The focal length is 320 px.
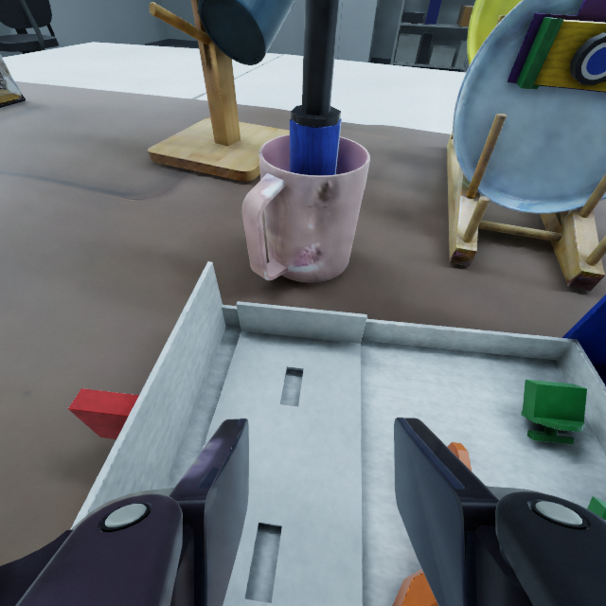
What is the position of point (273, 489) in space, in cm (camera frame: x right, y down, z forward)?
(-1.5, 9.1, 15.5)

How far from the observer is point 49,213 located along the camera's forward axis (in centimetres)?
33.6

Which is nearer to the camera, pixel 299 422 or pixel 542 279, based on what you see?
pixel 299 422

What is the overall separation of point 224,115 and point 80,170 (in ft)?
0.646

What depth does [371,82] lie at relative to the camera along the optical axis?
0.806 meters

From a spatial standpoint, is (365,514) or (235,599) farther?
(365,514)

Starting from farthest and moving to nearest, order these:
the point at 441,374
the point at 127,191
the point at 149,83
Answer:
the point at 149,83
the point at 127,191
the point at 441,374

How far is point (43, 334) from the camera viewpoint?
22.9 centimetres

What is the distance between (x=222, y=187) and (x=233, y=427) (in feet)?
1.237

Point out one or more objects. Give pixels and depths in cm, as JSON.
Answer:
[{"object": "wooden mug tree", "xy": [219, 154], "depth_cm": 42.5}, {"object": "pink mug", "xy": [315, 223], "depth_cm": 23.0}, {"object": "wooden plate rack", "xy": [586, 264], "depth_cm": 27.2}, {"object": "small green block", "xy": [549, 402], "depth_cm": 17.4}, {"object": "black shaft", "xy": [313, 18], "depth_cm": 17.4}]

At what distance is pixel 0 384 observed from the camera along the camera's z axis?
0.201 metres

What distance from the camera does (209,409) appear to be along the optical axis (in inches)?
7.46

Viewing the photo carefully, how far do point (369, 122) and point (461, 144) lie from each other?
1.081 feet

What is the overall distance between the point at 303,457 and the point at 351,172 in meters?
0.177

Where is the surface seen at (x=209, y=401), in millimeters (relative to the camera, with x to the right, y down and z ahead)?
(-57, 60, 193)

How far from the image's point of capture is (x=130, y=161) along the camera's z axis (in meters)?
0.430

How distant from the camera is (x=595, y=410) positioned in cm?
18.5

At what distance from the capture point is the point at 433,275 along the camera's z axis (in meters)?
0.290
